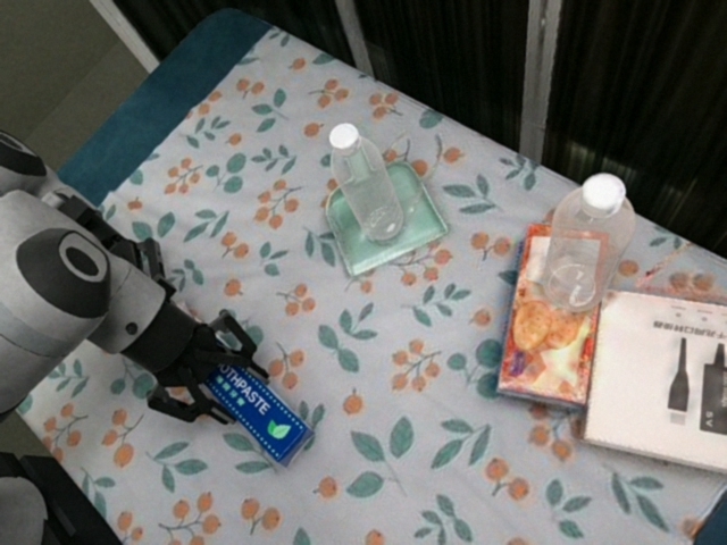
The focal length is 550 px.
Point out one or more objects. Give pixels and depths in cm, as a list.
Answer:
- clear bottle (603, 241): 44.9 cm
- blue toothpaste box (265, 417): 65.0 cm

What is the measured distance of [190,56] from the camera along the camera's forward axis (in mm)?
962

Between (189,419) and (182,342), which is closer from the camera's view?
(182,342)

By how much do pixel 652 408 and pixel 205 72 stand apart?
82.7 centimetres

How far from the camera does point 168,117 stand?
921 millimetres

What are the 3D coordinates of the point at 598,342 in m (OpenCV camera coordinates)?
(0.252, 0.075, 0.597)

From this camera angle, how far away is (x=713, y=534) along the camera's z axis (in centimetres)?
54.2

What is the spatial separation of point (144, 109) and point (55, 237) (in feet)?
1.78

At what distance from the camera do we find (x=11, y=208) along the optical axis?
0.50m

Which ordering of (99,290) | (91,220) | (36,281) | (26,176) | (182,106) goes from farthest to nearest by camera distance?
(182,106), (91,220), (26,176), (99,290), (36,281)

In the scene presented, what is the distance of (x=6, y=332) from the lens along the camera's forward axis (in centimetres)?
43.4

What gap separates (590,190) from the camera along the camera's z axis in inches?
16.85

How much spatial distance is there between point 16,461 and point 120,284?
1.273 feet

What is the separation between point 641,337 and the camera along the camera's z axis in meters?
0.59

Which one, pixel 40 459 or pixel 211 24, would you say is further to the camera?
pixel 211 24

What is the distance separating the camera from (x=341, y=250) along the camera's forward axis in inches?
29.07

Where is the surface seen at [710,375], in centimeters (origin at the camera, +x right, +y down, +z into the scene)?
(35.0, 10.4, 55.9)

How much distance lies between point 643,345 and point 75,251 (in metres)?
0.56
